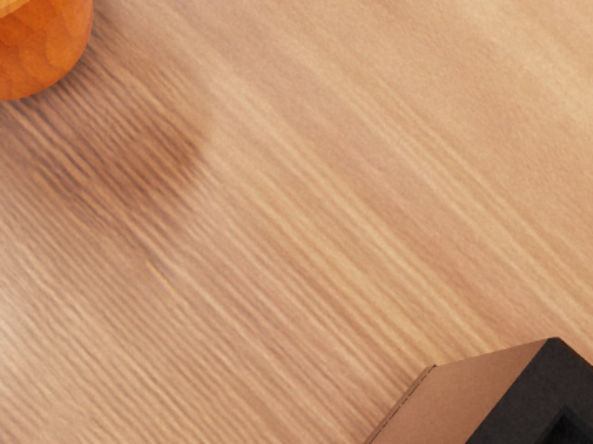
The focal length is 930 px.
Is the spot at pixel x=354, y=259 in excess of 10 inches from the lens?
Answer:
no
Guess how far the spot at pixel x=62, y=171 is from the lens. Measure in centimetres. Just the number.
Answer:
22.1
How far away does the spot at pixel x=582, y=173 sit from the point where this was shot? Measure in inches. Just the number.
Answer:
9.0
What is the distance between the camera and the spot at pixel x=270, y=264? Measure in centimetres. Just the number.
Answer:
21.9
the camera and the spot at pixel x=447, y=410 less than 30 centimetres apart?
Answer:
yes
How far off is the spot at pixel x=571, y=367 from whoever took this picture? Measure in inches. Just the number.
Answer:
5.0
